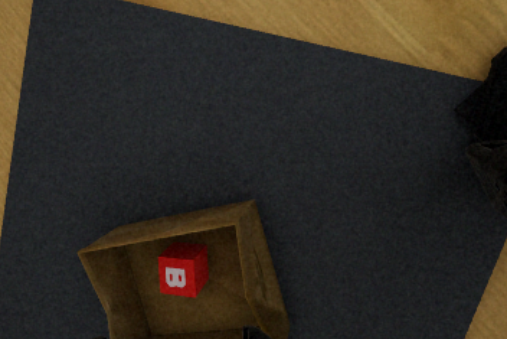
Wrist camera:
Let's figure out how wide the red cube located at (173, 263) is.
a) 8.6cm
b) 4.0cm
b) 4.0cm
